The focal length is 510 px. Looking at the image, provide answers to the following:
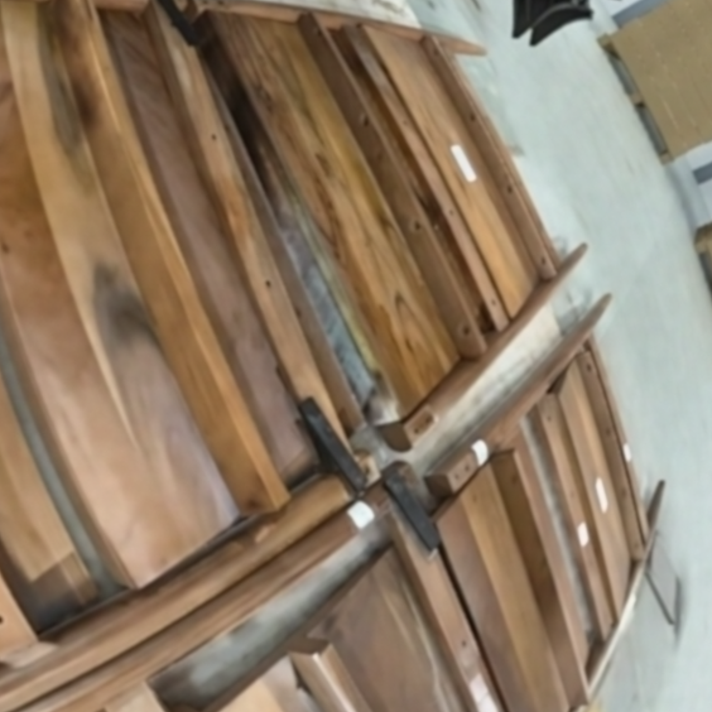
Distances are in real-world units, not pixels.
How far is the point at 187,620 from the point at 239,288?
0.976 ft

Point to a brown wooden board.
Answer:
(345, 181)

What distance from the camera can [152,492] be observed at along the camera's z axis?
13.80 inches

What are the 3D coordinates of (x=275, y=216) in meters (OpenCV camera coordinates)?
(-0.087, -0.151, 0.535)

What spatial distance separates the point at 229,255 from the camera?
468mm

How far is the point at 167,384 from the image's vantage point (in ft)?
1.262

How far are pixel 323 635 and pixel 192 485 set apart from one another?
0.196 metres

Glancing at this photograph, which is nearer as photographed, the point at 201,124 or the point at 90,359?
the point at 90,359

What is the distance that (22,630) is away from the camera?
269mm

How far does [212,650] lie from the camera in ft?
1.271

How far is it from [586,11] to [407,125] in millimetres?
364

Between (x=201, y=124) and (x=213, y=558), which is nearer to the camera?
(x=213, y=558)

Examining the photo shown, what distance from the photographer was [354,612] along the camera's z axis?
1.537ft

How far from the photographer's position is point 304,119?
1.836ft

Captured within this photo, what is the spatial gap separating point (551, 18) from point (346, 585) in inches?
33.96

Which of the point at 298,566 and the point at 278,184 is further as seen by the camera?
the point at 278,184

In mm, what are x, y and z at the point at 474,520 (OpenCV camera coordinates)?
(145, 206, 600)

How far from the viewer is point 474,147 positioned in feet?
2.886
